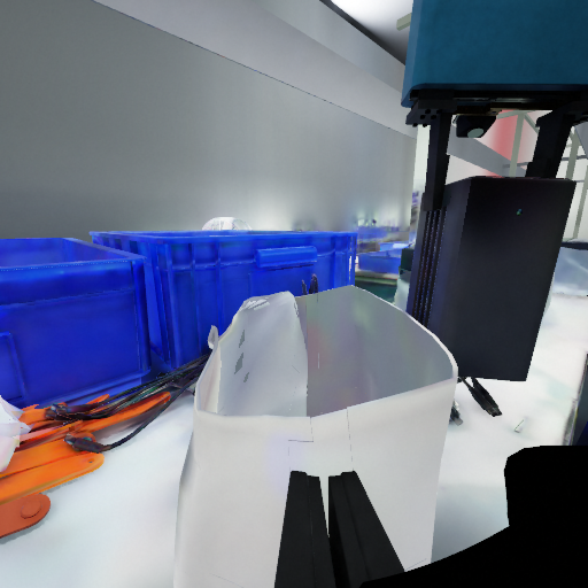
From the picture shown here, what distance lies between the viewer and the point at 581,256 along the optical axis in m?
0.804

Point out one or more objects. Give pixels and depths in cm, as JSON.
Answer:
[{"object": "black cable", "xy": [69, 411], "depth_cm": 26.8}, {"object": "orange strap", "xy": [63, 449], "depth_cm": 25.4}, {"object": "black power box", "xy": [493, 324], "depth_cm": 21.3}]

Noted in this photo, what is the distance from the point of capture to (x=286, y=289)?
47.9 cm

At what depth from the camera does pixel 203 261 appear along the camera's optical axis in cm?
37.6

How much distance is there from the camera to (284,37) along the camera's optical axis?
1023mm

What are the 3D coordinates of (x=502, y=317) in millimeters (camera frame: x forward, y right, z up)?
(211, 149, -17)

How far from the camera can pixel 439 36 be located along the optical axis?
0.199 m

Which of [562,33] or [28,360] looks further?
[28,360]

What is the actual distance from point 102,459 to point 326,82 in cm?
140.2

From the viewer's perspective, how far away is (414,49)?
214 millimetres

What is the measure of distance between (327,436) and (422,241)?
24.6cm

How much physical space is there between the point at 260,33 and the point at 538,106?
1.060 meters

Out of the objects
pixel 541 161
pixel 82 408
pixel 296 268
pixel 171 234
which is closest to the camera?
pixel 541 161

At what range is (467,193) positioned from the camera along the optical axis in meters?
0.198

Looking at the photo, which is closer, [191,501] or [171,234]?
[191,501]

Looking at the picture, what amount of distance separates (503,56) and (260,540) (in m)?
0.295

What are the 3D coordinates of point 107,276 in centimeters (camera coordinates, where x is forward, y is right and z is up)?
(31.3, -19.8, 1.9)

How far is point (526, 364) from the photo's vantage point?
8.57 inches
